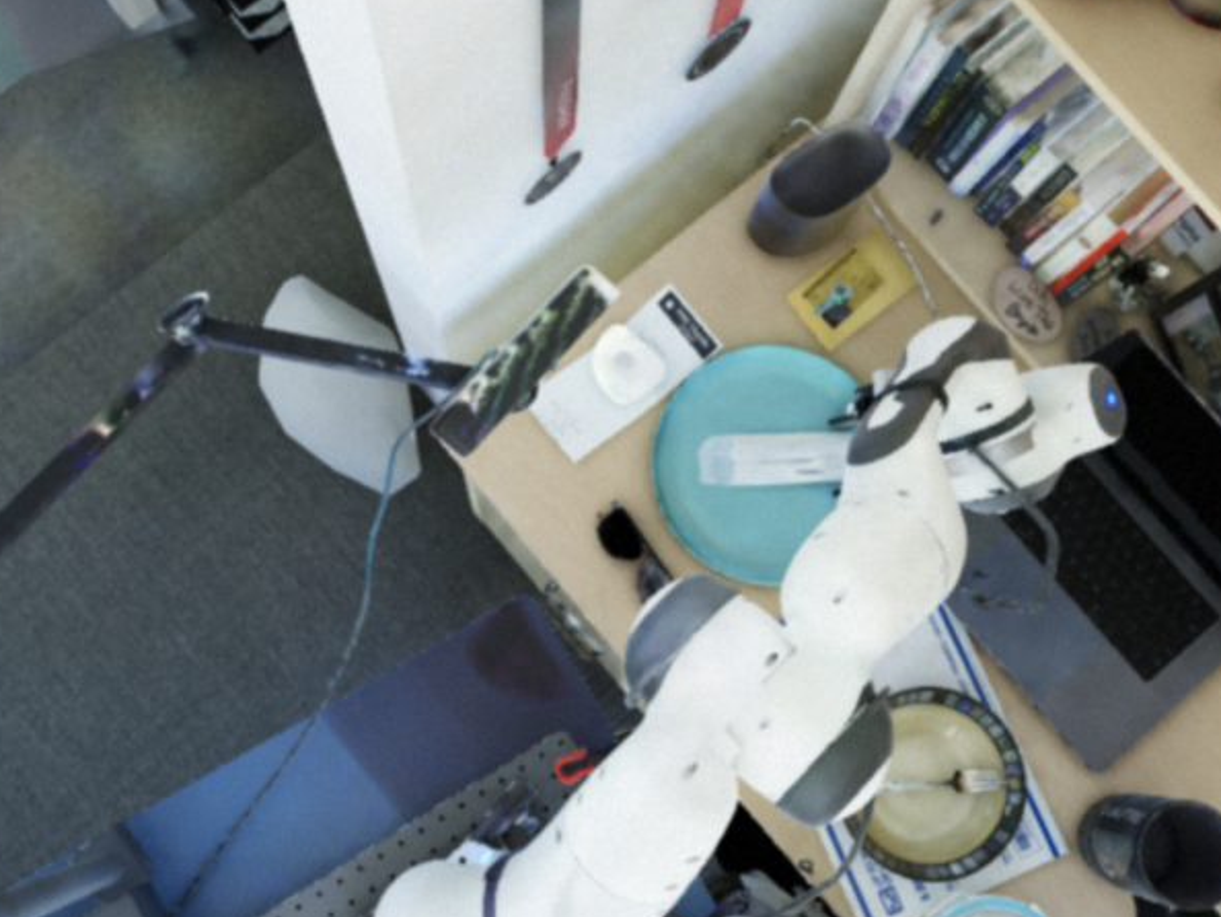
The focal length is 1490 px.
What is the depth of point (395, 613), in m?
2.380
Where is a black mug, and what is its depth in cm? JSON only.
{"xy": [1117, 827], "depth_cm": 149.4}
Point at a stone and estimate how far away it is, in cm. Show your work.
Location: (1041, 311)
Edge pixels: (997, 277), (1054, 334)
Apparent span = √((1054 - 997)² + (334 - 277)²) = 81 px
True span ≈ 8.9 cm
Distance = focal length · true span / apparent span = 1490 · 8.9 / 81 = 163.7 cm
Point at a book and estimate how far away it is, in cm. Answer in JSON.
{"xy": [1172, 186], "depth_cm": 147.0}
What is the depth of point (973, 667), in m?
1.629
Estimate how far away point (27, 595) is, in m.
2.369
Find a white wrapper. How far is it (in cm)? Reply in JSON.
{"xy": [817, 453], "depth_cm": 164.7}
